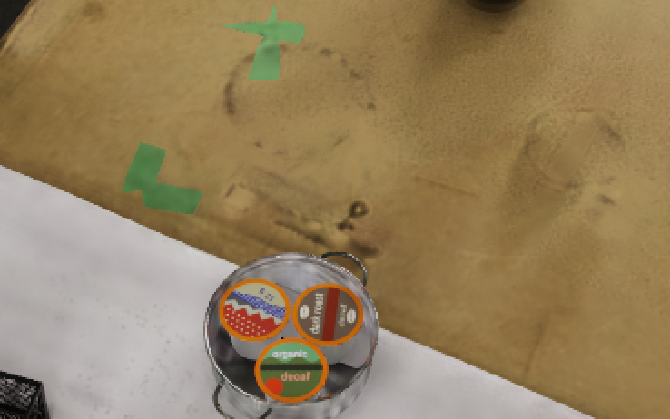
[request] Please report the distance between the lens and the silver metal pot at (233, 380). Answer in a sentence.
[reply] Seen from the camera, the silver metal pot at (233, 380) lies at a depth of 1.48m.
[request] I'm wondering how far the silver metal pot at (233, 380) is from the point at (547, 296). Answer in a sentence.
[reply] As the crow flies, the point at (547, 296) to the silver metal pot at (233, 380) is 0.24m.
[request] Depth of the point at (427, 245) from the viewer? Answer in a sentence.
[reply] Measured from the camera, the point at (427, 245) is 1.54m away.
